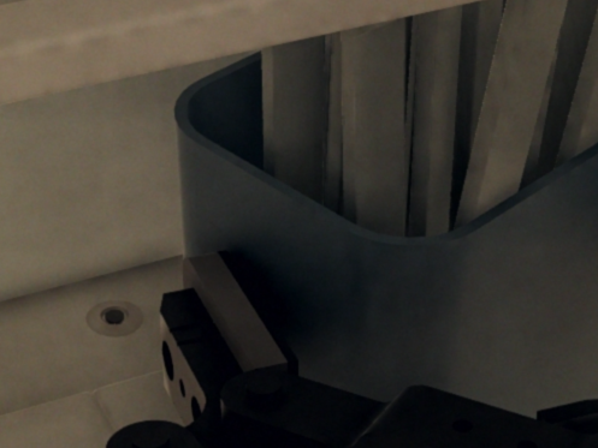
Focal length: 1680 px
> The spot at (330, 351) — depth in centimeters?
26.4 centimetres
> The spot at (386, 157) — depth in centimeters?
25.7 centimetres
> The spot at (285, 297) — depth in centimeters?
26.7 centimetres
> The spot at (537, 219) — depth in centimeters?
26.1 centimetres
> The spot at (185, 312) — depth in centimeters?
26.1 centimetres
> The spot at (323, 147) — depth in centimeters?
27.2 centimetres
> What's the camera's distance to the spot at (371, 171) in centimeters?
25.6 centimetres
